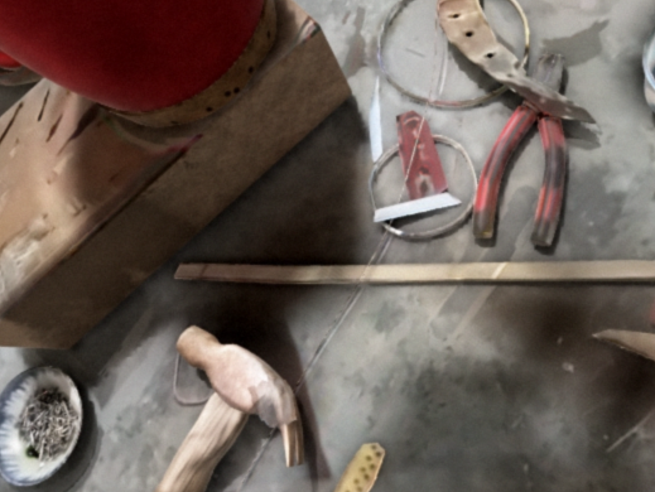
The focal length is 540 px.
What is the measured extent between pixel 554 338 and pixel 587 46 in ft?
0.808

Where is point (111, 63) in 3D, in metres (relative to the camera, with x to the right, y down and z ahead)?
(-0.124, -0.106, 0.326)

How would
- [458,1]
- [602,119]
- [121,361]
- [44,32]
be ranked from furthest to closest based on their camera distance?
[121,361] → [458,1] → [602,119] → [44,32]

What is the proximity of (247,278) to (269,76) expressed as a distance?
0.552 feet

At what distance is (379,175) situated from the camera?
0.462m

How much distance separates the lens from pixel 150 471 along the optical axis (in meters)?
0.457

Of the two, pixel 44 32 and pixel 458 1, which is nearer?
pixel 44 32

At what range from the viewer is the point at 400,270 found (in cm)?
42.3

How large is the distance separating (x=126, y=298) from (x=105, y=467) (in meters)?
0.145

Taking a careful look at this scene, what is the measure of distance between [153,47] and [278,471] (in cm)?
31.0

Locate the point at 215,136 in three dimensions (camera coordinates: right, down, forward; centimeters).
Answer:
(-8.4, -8.3, 41.9)

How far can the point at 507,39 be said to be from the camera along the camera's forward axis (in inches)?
18.00

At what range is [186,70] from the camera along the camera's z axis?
1.147 ft

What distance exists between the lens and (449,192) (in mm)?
435

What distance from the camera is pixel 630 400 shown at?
34.7 cm

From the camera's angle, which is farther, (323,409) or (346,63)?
(346,63)

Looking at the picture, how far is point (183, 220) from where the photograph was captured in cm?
47.7

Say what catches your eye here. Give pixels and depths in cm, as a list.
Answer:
- red handled pliers [548,124]: 40.5 cm
- thin wooden stick [643,273]: 36.0 cm
- wooden handled hammer [235,395]: 40.7 cm
- wooden block [39,257]: 42.5 cm
